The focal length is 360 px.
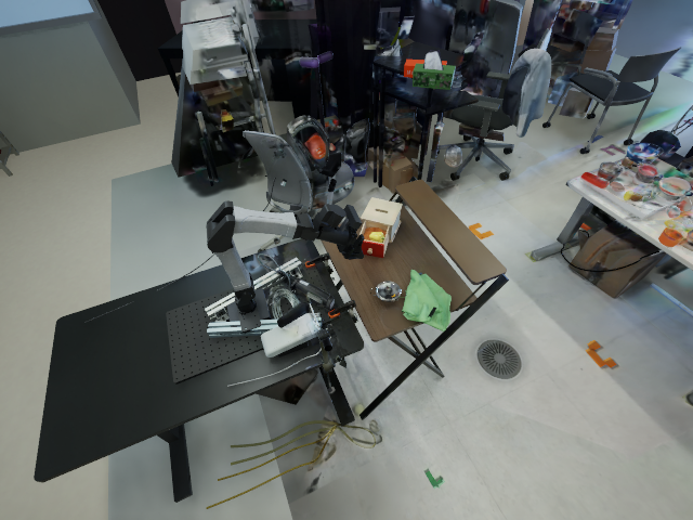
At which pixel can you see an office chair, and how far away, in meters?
[517, 99], 2.466 meters

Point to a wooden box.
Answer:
[382, 207]

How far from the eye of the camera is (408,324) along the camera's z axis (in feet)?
4.353

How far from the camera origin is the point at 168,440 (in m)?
1.671

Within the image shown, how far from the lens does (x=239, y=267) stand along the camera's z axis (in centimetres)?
112.0

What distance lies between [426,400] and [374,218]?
0.993 m

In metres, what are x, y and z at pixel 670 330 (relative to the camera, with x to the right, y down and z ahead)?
(1.845, 0.403, 2.026)

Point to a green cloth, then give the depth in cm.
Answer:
(433, 303), 136.1 cm

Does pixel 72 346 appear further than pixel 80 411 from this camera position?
Yes

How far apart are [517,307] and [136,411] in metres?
2.015

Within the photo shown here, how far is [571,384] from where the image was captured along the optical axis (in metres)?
1.858

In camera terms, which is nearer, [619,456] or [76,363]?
[76,363]

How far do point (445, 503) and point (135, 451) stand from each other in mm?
1484

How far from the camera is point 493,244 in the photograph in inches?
99.61

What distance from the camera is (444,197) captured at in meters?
2.892

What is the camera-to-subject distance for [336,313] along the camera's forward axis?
1308 millimetres

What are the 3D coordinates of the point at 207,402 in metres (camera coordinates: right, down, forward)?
(-0.444, 0.454, 1.137)

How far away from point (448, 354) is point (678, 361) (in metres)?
1.208

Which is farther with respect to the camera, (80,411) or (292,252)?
(292,252)

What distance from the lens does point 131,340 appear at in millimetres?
1299
